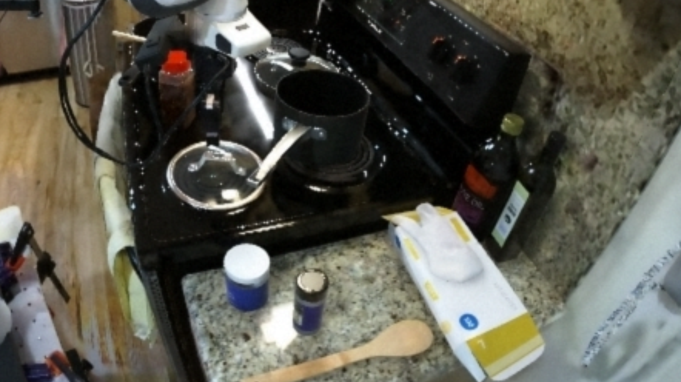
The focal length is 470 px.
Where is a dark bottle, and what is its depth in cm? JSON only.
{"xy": [524, 201], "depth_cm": 73.9}
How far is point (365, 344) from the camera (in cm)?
63.9
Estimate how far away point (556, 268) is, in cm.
78.6
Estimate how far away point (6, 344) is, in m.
0.55
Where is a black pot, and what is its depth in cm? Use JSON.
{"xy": [318, 130], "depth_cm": 78.8}
